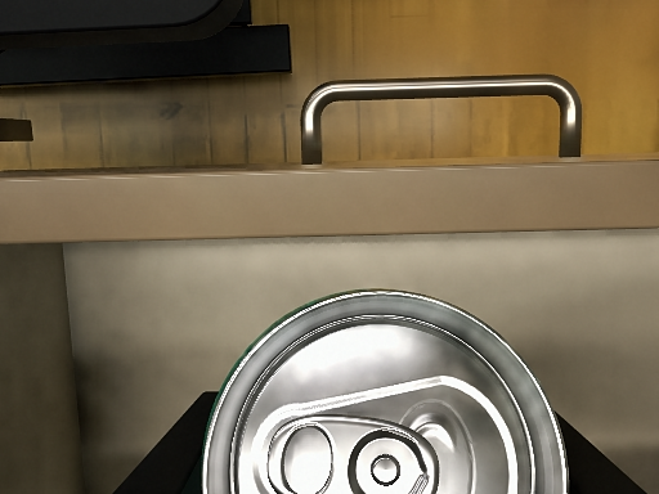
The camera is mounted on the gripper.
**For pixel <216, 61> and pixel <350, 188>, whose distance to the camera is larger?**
pixel <216, 61>

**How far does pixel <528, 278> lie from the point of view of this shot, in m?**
~0.297 metres

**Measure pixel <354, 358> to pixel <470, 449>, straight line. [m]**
~0.022 metres

